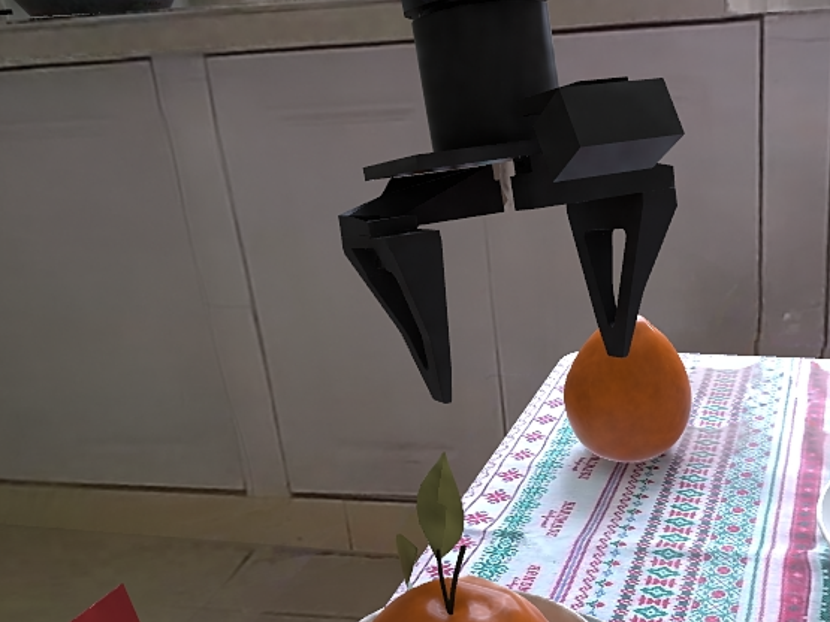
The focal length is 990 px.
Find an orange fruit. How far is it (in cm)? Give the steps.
Location: (597, 407)
Endpoints: (567, 414), (686, 372)
Size in the image = sqrt((686 - 567)^2 + (414 - 372)^2) = 126 px
Physical size: about 7.8 cm
Distance = focal length * physical size / size in the image = 990 * 7.8 / 126 = 61.3 cm
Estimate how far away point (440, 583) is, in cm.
33.3
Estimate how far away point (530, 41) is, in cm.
39.1
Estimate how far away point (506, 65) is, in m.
0.387
